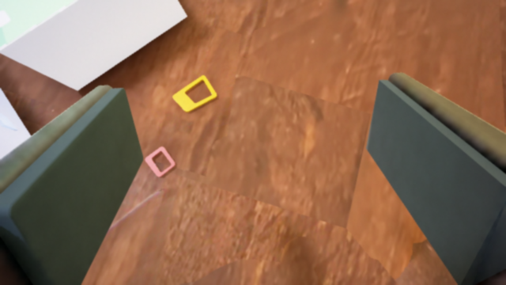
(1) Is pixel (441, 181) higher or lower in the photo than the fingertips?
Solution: lower
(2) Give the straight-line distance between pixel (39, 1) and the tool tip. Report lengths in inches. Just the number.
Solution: 5.8
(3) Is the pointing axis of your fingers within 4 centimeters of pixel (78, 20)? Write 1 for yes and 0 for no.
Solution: 0
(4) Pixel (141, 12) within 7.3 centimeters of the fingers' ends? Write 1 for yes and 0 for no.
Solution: 0
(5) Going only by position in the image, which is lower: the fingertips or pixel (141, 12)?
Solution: the fingertips
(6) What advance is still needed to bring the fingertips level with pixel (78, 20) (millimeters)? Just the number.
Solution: 105
